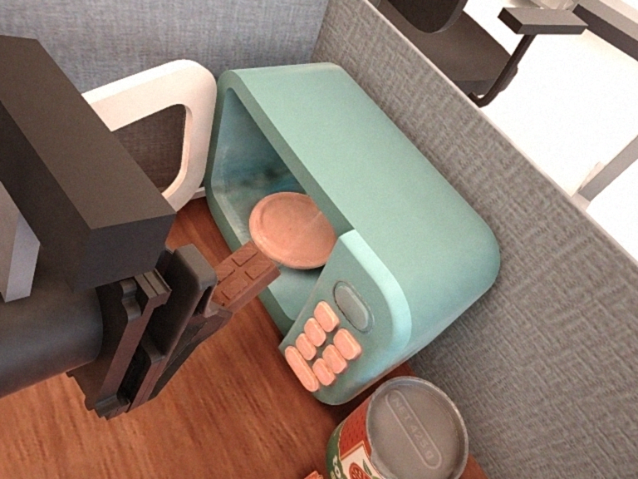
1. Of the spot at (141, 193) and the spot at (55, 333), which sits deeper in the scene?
spot at (55, 333)
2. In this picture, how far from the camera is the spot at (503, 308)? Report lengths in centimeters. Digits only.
30.5
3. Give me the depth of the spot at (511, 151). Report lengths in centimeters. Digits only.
26.8
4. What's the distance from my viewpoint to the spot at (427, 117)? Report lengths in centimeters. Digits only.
31.1
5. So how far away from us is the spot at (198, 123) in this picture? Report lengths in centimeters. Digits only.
35.2
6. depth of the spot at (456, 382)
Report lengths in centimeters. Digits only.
36.3
